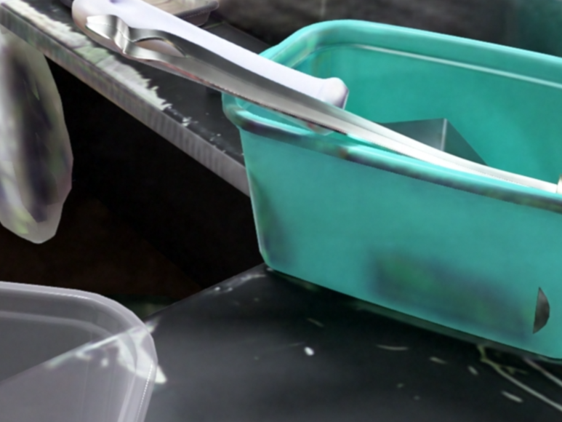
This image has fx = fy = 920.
- range the metal kitchen utensil near [286, 102] to point [359, 33] (inches): 5
- point [481, 347] z distance from camera (inches): 17
- lens-to-metal kitchen utensil near [286, 102] distance (inches): 15
- point [261, 395] z-depth (inches): 16
- point [249, 138] or point [359, 33] in front: point [249, 138]
- point [528, 100] camera distance (inches): 19
